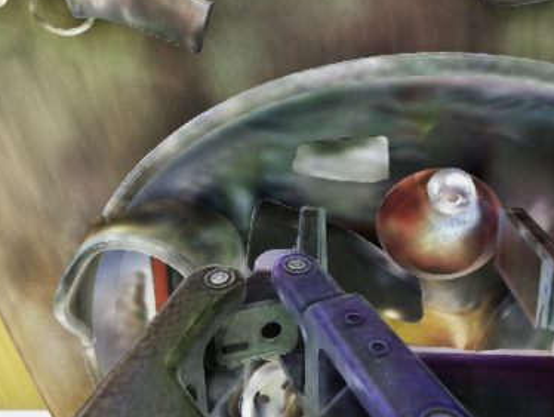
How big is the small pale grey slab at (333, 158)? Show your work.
Real span: about 3.5 cm
Endpoints: (294, 158), (388, 158)
Apparent span = 388 - 294 = 94 px
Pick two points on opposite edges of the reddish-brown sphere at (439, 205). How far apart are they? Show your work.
Real span: about 4.2 cm
Endpoints: (439, 167), (439, 278)
Apparent span = 278 - 167 = 111 px
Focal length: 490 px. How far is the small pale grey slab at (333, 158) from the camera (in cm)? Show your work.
Distance = focal length * real span / apparent span = 490 * 3.5 / 94 = 18.2 cm
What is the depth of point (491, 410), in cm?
8.0
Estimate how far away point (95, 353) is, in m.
0.21
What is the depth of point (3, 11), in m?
0.19
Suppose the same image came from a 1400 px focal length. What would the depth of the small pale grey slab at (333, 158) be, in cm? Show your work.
Distance = focal length * real span / apparent span = 1400 * 3.5 / 94 = 52.1 cm
